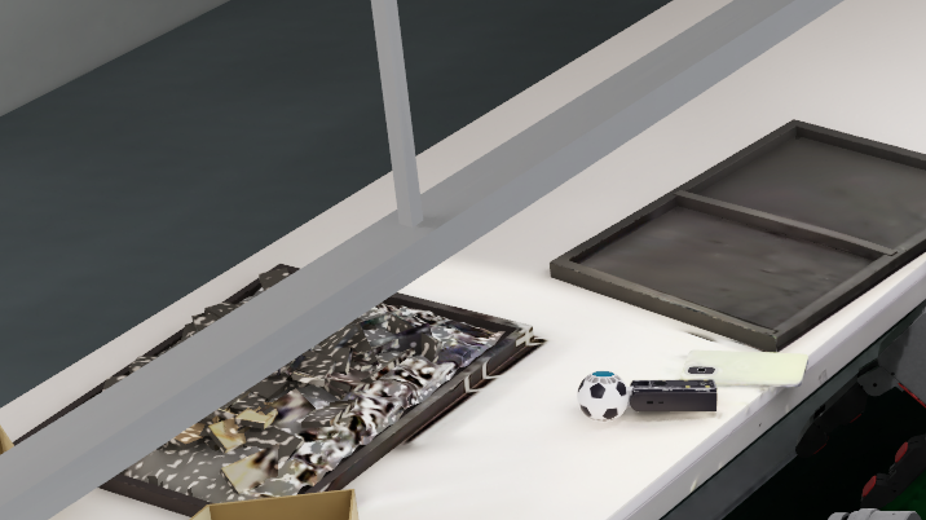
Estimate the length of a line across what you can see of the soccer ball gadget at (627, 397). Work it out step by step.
Physical span: about 17.6 cm
Edges: (577, 397), (717, 397)
Span in pixels = 717 - 577 = 140 px
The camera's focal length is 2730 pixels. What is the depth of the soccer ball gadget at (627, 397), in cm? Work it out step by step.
Depth = focal length * physical span / span in pixels = 2730 * 17.6 / 140 = 343.2 cm
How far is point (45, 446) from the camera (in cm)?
221.5
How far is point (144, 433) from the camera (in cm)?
225.3
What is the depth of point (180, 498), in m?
3.33
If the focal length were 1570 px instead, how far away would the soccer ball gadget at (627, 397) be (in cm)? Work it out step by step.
Depth = focal length * physical span / span in pixels = 1570 * 17.6 / 140 = 197.4 cm
